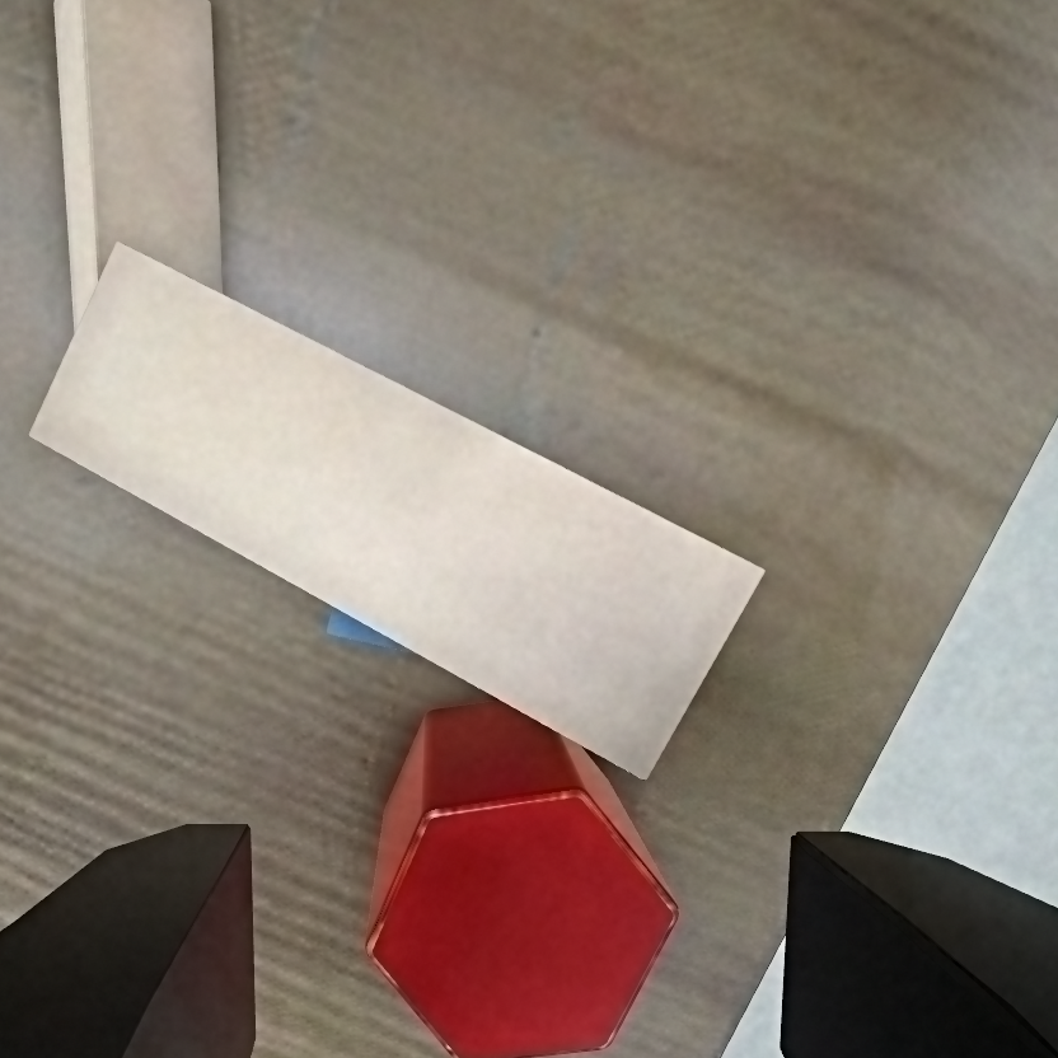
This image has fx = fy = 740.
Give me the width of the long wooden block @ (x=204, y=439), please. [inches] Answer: 1.1
